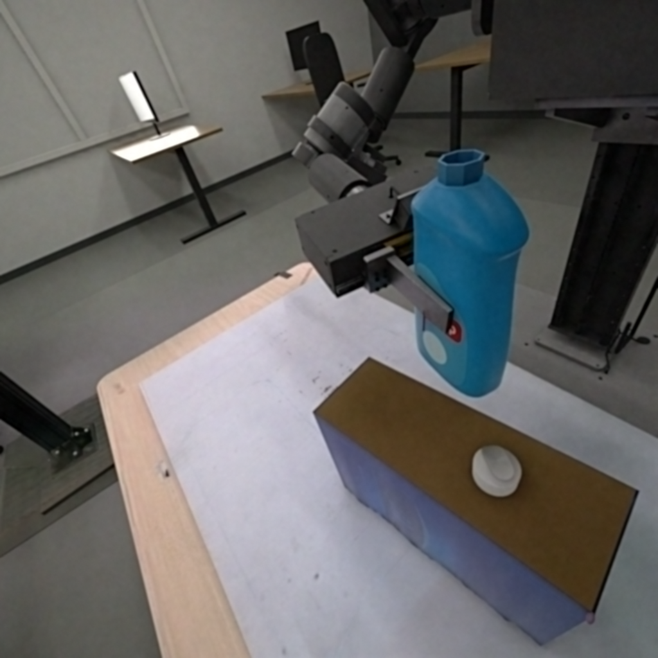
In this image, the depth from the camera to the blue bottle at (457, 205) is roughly 20.2 cm.
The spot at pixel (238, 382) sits 64.0 cm from the camera.
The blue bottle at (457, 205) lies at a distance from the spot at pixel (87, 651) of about 141.5 cm.
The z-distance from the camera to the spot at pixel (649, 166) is 63.3 cm.
